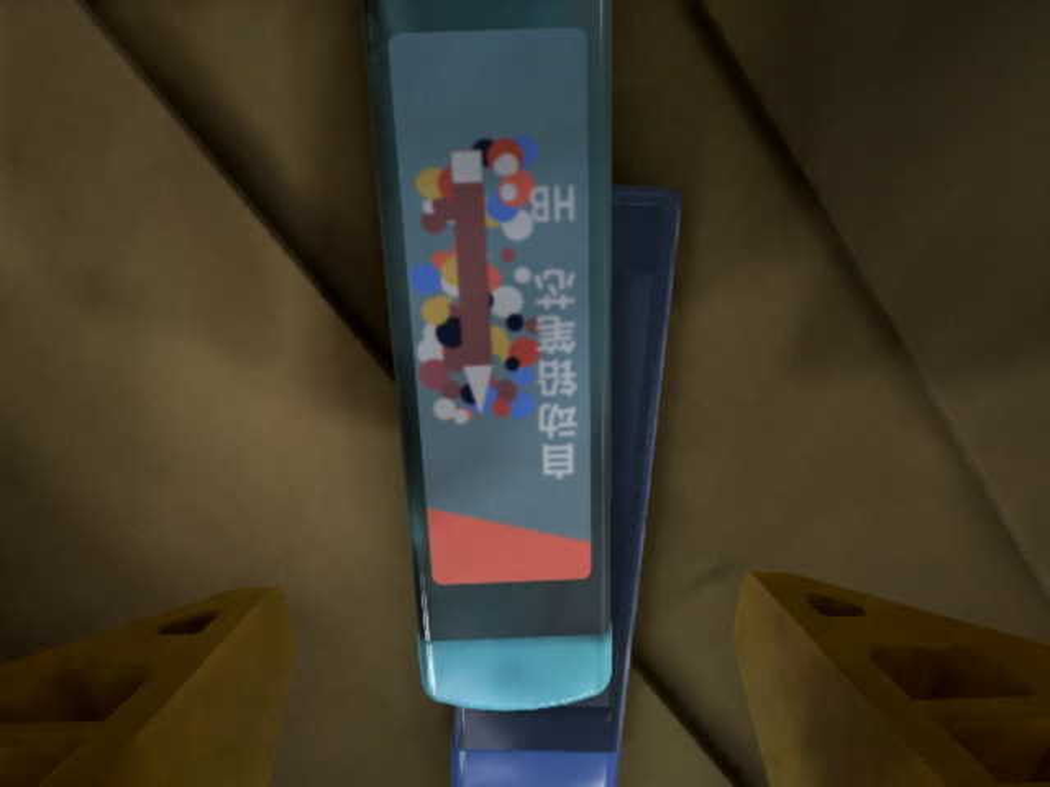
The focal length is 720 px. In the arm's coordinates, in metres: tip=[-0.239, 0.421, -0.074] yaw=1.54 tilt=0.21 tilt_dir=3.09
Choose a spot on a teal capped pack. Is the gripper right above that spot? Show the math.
Teal capped pack: at (497, 525)
Where the gripper would land: (509, 558)
Gap right in the picture ≈ -0.001 m
Gap up in the picture ≈ 0.005 m
Picture right, in the arm's axes = (cos(yaw), sin(yaw)) = (cos(1.54), sin(1.54)) = (0.031, 1.000)
Picture up, in the arm's axes = (-sin(yaw), cos(yaw)) = (-1.000, 0.031)
Move = gap right * picture right + gap up * picture up = -0.001 * (0.031, 1.000) + 0.005 * (-1.000, 0.031) = (-0.005, -0.001) m
Goal = tip + move = (-0.239, 0.421) + (-0.005, -0.001) = (-0.244, 0.420) m
Length of the move = sqrt((-0.005)^2 + (-0.001)^2) = 0.005 m
Lined up (within 0.02 m)? 0.005 < 0.02, so yes
